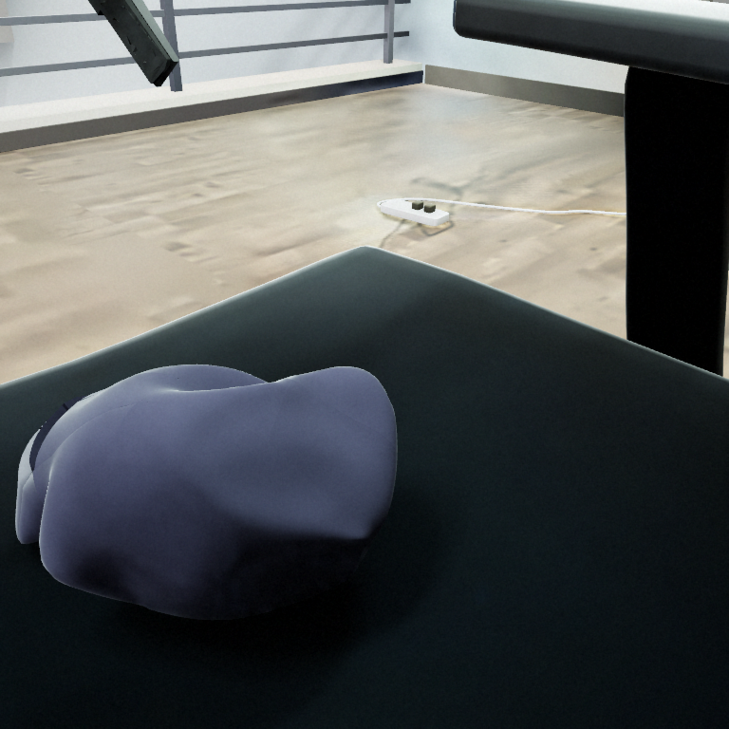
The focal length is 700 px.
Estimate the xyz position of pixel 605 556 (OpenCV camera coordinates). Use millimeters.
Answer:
(103, 82, 297)

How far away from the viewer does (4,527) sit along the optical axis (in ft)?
0.995

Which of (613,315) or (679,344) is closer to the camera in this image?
(679,344)

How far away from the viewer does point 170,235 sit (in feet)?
6.352

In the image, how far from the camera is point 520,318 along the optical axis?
0.448 meters

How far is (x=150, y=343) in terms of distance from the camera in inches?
17.98

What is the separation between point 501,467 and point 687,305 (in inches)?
6.76

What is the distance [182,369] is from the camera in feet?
0.922

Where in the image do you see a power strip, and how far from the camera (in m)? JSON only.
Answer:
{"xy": [422, 216], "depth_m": 2.031}

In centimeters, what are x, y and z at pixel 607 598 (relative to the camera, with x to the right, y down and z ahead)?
(9.8, 9.4, 28.0)

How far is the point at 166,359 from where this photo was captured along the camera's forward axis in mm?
438

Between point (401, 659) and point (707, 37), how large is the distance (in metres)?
0.320

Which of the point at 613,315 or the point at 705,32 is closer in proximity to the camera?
the point at 705,32

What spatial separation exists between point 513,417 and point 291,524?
0.180 meters

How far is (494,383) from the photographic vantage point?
39.8 centimetres

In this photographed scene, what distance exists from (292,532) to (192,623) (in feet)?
0.228

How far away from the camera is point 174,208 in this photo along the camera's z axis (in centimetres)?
214.0

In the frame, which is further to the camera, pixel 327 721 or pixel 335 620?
pixel 335 620
